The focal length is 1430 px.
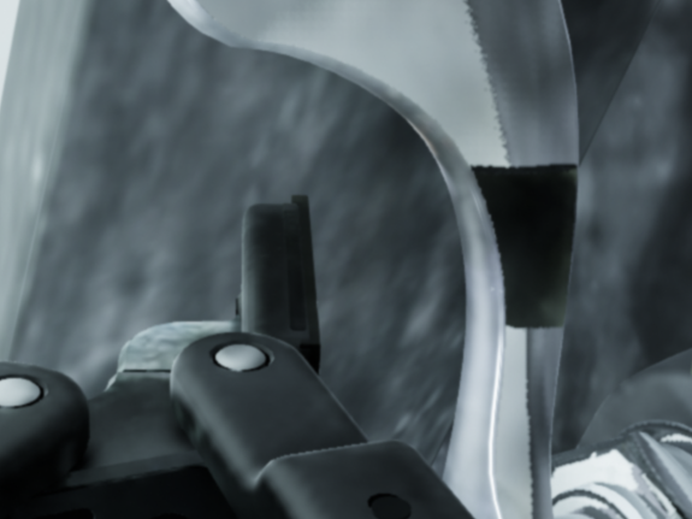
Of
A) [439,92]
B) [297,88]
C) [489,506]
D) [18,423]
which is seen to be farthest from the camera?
[297,88]

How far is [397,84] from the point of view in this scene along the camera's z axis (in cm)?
15.0

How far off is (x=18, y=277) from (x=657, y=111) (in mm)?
104

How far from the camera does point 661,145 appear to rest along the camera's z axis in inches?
9.06

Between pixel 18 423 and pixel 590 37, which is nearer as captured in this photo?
pixel 18 423

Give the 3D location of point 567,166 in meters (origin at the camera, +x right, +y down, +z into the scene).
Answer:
(0.026, -0.011, 0.167)

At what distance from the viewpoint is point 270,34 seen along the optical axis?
139mm

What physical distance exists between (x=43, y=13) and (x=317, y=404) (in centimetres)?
7.9

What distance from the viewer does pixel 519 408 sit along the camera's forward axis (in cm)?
17.3

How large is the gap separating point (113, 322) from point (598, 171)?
0.087 m

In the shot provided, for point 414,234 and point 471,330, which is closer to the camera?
point 471,330

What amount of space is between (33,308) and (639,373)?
0.285ft

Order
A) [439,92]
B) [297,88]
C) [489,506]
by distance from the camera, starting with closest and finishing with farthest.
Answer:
[439,92], [489,506], [297,88]

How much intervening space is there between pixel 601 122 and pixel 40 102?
101 millimetres

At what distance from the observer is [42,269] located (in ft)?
0.632

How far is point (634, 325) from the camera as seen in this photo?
24.0cm

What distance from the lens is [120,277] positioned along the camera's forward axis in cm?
20.2

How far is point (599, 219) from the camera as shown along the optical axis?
243 mm

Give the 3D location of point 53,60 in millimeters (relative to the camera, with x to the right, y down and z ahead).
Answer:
(-36, -24, 173)

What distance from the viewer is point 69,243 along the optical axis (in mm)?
192

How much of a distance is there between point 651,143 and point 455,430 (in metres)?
0.077

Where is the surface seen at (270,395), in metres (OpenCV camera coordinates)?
(-0.006, 0.011, 0.117)
